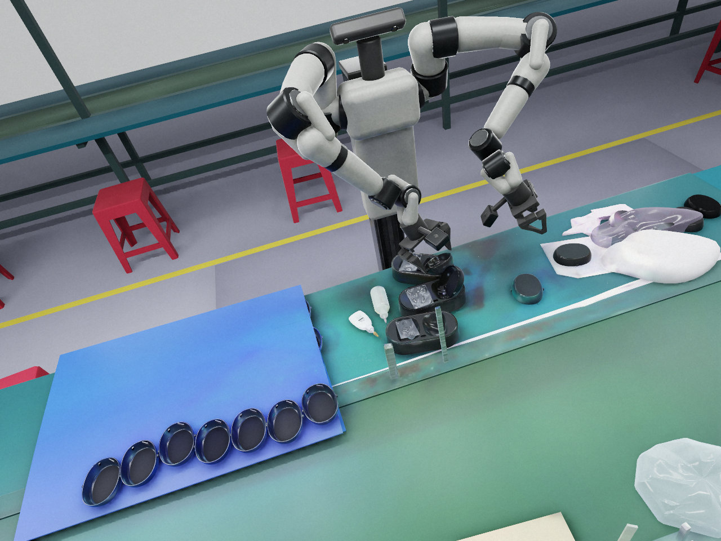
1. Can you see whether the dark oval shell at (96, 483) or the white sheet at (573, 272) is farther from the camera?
white sheet
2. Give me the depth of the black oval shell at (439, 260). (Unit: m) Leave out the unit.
1.249
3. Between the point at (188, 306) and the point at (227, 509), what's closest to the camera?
point at (227, 509)
